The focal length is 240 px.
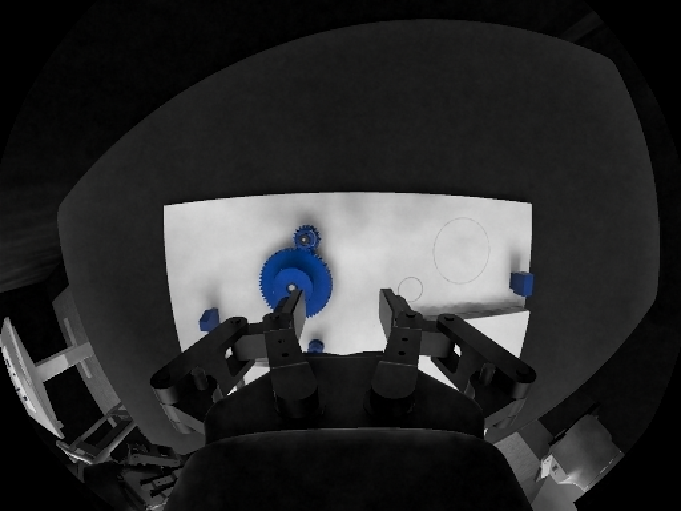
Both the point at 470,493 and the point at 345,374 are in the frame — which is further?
the point at 345,374

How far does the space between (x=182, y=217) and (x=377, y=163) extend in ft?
0.630

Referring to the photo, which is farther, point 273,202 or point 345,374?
point 273,202

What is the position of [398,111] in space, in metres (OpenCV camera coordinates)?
(0.054, -0.135, 0.195)

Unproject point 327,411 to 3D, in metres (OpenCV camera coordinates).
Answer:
(-0.003, 0.043, 0.057)

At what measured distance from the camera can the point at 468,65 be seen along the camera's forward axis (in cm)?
18.5

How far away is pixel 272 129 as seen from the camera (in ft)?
0.651

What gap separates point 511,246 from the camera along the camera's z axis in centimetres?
20.3

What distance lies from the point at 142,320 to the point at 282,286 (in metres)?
0.210

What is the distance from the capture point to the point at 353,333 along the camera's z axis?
0.214 metres

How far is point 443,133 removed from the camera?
197mm

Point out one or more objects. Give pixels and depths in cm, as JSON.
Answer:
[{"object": "table", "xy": [85, 353], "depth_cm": 69.7}]

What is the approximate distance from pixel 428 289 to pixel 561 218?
0.662ft

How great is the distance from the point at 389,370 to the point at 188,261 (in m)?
0.220

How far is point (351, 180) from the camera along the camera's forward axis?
20.4cm

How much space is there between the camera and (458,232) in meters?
0.202

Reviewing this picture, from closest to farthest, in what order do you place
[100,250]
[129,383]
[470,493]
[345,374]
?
[470,493] < [345,374] < [100,250] < [129,383]

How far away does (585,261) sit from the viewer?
0.210 metres
